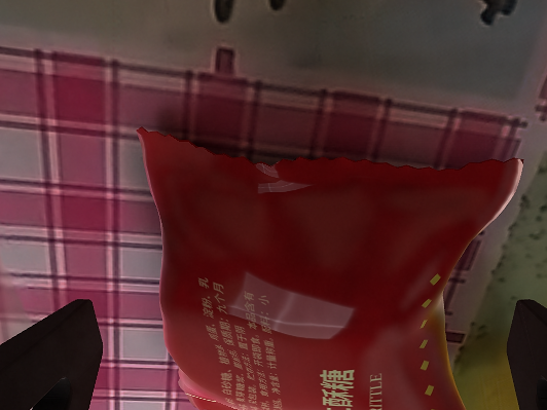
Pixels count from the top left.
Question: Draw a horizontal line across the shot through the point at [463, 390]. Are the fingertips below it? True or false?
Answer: false

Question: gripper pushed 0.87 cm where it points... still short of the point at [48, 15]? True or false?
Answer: true

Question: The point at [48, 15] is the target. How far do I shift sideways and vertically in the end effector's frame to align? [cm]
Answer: left: 4.6 / up: 5.7

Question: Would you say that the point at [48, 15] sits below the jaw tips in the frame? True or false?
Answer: false

